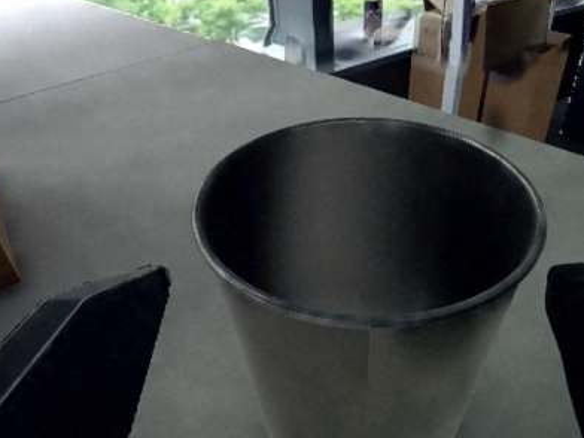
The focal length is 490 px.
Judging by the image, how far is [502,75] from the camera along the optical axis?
4.885 feet

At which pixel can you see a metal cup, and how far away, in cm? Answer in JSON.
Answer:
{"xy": [410, 282], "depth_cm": 12.7}

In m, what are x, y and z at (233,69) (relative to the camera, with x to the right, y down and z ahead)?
(-0.044, -0.116, 0.378)

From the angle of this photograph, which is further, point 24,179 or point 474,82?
point 474,82

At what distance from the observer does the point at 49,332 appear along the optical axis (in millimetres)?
68

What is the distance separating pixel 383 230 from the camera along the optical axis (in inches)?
4.82

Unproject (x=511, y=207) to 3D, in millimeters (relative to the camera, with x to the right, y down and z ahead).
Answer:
(42, -2, 89)

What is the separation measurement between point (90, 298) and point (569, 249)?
183 mm

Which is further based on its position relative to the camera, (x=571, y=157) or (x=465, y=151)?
(x=571, y=157)

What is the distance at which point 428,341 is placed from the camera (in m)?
0.067

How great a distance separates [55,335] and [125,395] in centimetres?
2.2

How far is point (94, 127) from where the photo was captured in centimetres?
30.5

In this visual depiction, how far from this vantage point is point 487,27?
1337mm

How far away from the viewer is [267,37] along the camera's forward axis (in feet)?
4.093

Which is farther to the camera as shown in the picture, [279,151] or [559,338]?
[279,151]

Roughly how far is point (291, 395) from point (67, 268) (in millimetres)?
148

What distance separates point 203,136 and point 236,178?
7.74 inches

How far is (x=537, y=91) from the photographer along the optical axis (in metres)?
1.458
